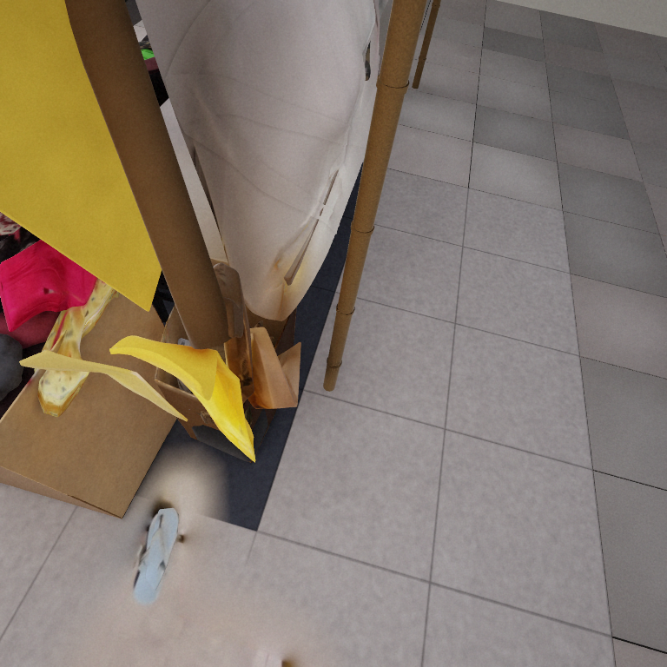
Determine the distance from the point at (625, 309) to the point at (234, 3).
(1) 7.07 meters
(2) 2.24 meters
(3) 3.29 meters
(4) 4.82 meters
2
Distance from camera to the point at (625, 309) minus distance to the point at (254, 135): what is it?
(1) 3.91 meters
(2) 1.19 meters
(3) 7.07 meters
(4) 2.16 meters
2
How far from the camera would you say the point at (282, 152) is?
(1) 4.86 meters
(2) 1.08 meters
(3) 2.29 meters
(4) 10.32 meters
2
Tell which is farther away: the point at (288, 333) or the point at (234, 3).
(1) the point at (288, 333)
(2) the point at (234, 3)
1
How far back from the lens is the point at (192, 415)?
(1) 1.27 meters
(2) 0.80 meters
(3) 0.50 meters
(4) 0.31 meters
1
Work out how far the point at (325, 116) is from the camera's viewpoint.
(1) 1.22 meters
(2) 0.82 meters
1
